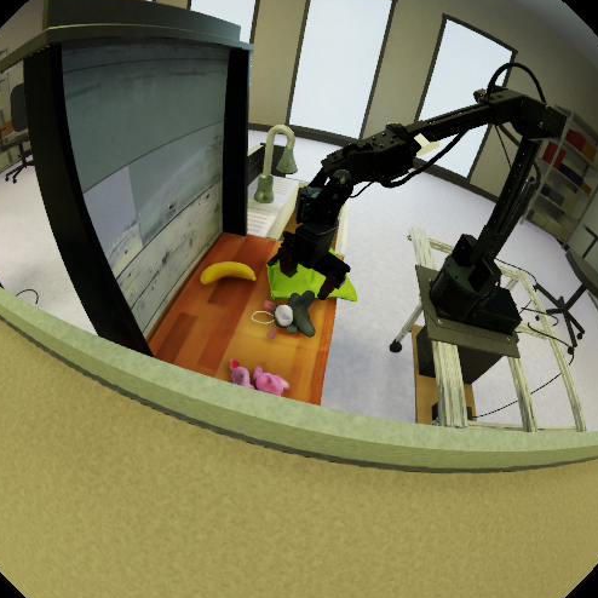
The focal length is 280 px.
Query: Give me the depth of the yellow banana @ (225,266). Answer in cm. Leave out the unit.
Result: 43.1
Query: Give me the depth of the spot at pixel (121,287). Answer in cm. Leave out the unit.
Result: 26.2
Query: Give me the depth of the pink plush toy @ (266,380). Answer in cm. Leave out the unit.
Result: 31.1
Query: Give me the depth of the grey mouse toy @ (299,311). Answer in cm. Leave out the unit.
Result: 38.6
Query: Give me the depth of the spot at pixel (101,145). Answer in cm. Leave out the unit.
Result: 16.8
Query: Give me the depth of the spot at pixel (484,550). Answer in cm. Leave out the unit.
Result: 10.0
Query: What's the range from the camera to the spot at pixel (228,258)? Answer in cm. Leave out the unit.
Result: 48.2
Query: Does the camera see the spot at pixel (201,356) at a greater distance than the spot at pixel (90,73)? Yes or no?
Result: yes
